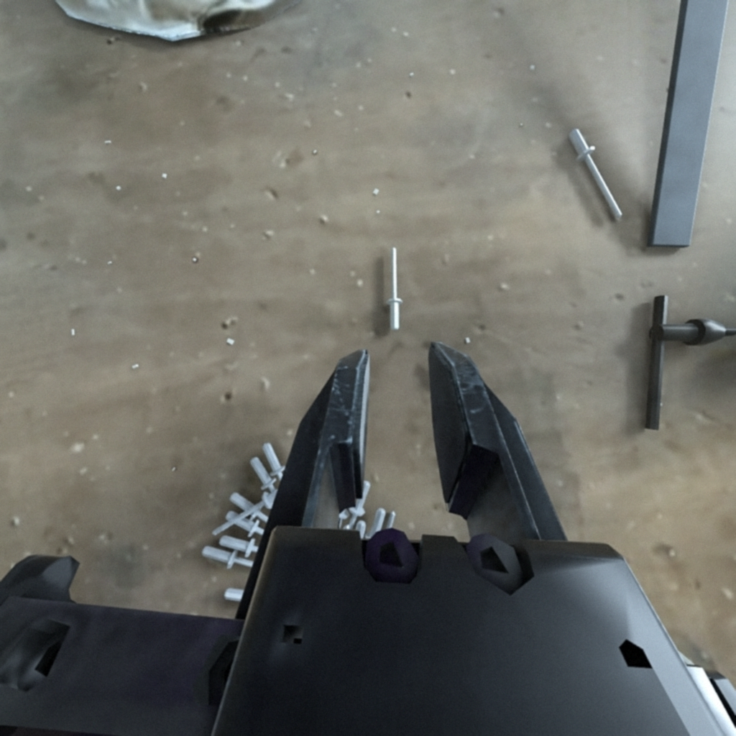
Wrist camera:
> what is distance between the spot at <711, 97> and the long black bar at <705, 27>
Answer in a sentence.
That's roughly 28 mm.
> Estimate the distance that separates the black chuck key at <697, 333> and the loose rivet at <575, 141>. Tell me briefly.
106 mm
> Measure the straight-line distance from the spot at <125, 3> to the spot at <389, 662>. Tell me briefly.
285 mm
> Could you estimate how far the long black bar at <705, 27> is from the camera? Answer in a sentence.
I'd estimate 120 mm.
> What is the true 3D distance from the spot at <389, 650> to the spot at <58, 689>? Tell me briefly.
About 34 mm, straight-line.
